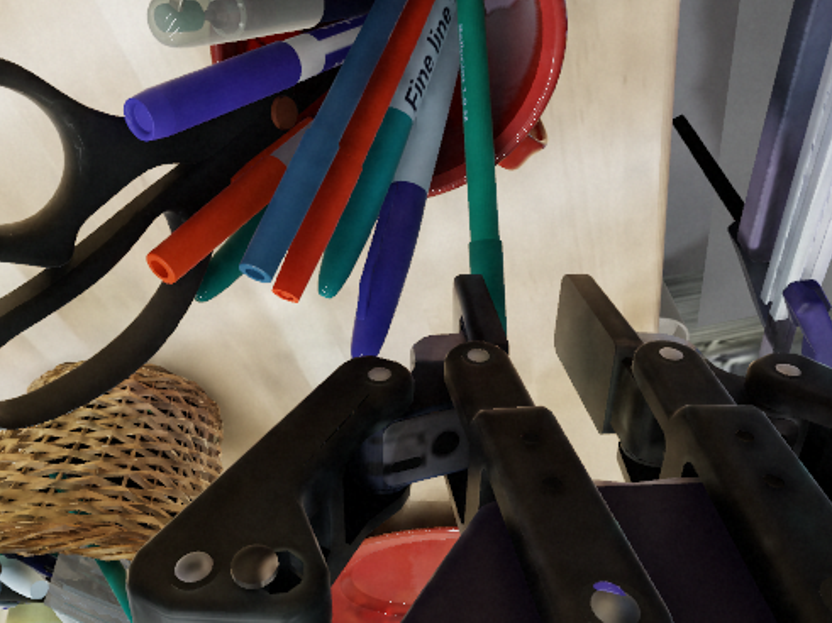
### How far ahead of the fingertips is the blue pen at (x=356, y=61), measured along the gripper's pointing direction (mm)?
30 millimetres from the fingertips.

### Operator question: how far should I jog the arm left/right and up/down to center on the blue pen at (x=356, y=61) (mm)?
Shift 40 millimetres left and 56 millimetres up.

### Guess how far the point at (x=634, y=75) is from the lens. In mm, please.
Roughly 267 millimetres.

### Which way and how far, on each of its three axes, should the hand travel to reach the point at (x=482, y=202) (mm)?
Move the gripper 6 millimetres left, 19 millimetres up and 26 millimetres forward.

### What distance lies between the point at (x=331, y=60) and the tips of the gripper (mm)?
Around 80 millimetres to the point at (x=331, y=60).

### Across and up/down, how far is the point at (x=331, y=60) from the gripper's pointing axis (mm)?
The sideways and vertical offset from the gripper's axis to the point at (x=331, y=60) is 47 millimetres left and 56 millimetres up.

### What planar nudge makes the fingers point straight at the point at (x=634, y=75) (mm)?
I'd say 69 millimetres right and 39 millimetres up.

